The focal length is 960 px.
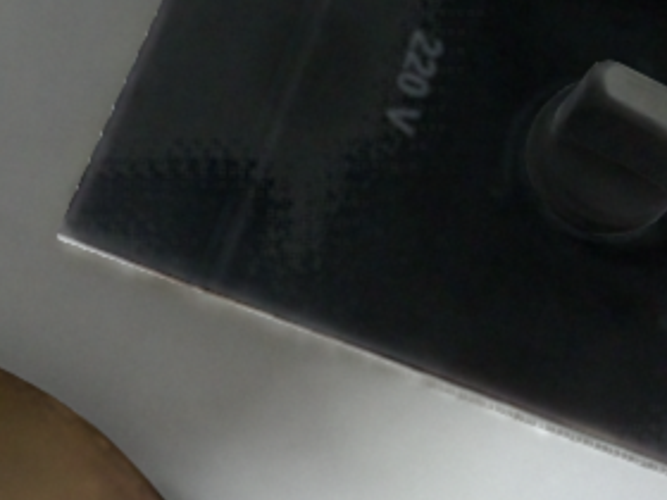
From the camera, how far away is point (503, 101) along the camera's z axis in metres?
0.235

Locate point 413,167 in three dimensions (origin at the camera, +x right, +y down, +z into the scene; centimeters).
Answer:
(1.9, -1.9, 22.5)

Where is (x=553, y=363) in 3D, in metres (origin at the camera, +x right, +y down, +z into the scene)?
(0.050, 0.026, 0.215)

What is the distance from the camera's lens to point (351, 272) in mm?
214

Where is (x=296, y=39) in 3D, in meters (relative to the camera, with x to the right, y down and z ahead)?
(-0.008, -0.048, 0.231)

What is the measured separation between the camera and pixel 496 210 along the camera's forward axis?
225 millimetres

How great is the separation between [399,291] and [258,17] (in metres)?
0.072

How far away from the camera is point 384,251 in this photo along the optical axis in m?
0.217

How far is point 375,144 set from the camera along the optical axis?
0.739ft

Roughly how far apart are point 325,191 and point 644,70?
0.298 ft

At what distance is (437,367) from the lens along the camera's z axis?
210mm

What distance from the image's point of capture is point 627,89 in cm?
20.4

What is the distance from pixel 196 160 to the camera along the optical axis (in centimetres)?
21.6

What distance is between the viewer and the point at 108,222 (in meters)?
0.208
